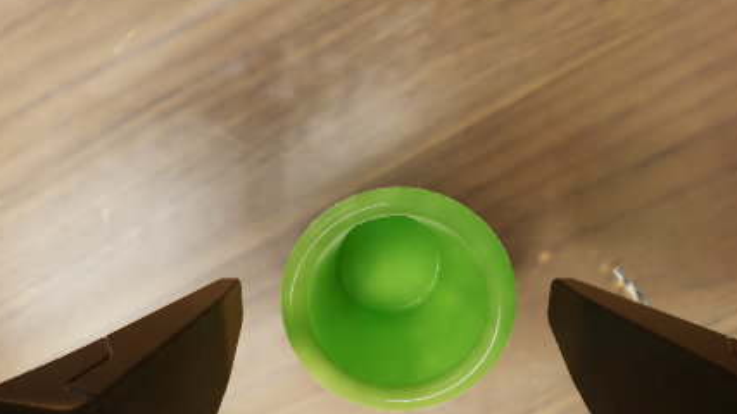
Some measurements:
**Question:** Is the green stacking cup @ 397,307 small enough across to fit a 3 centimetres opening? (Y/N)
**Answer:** N

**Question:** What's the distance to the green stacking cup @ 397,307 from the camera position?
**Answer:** 13.6 centimetres

